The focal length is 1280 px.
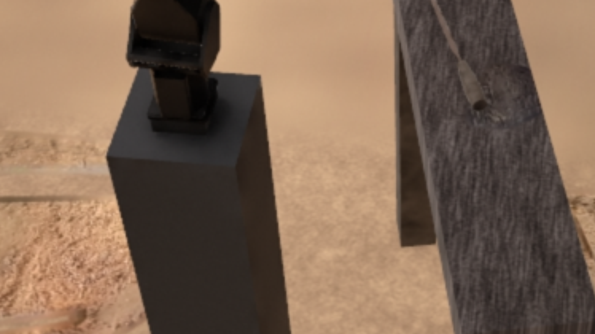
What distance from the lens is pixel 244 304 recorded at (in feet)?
4.970

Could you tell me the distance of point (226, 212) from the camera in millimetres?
1395

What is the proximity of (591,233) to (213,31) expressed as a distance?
54.86 inches

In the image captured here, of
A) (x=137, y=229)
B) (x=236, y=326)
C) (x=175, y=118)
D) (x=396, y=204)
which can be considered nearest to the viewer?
(x=175, y=118)

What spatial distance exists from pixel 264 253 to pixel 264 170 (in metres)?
0.108

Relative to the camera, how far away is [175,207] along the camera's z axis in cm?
140.4

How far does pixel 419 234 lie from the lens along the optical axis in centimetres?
250.9

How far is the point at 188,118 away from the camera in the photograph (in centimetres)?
135.4

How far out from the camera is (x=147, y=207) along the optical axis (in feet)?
4.633

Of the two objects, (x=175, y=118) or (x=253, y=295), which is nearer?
(x=175, y=118)

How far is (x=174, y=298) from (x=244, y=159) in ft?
0.784

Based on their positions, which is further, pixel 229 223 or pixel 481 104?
pixel 481 104

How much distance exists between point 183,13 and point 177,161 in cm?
16.7

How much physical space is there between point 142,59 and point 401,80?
0.959 m

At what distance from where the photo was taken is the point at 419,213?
8.085 feet

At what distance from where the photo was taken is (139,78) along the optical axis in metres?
1.440

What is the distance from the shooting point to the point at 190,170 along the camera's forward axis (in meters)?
1.355

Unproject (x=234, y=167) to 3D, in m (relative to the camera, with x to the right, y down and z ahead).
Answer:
(-0.065, 0.001, 1.339)

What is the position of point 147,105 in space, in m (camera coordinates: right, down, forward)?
(-0.164, -0.067, 1.409)

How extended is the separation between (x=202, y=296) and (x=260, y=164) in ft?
0.580

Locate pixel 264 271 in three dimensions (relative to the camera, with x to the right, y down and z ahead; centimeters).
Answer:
(-3.9, 12.6, 155.2)

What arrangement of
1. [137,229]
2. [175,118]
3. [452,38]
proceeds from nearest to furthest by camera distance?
[175,118] → [137,229] → [452,38]

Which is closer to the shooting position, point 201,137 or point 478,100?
point 201,137
